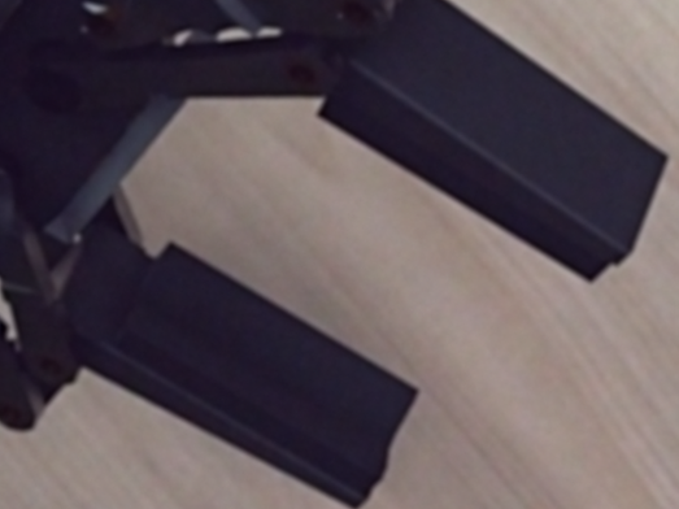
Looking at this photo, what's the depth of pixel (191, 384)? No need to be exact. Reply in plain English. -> The camera is 73 centimetres from pixel (191, 384).
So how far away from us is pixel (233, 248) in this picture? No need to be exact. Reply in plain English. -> Looks like 82 centimetres.
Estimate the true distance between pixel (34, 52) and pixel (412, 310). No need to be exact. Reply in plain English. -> Close to 17 centimetres.
